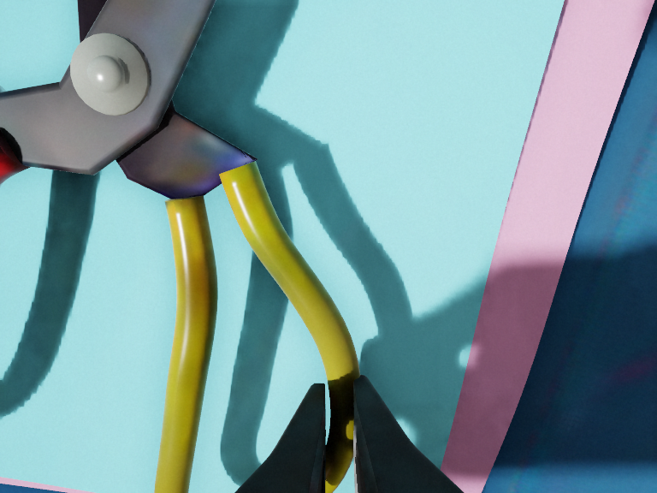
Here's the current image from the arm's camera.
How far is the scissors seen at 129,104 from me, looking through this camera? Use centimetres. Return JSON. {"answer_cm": 8.8}
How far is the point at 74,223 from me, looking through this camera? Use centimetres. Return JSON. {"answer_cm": 11.8}
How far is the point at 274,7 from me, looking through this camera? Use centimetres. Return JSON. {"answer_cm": 10.3}
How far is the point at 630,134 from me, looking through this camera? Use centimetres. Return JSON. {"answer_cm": 11.6}
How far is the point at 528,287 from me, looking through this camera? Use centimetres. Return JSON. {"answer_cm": 12.3}
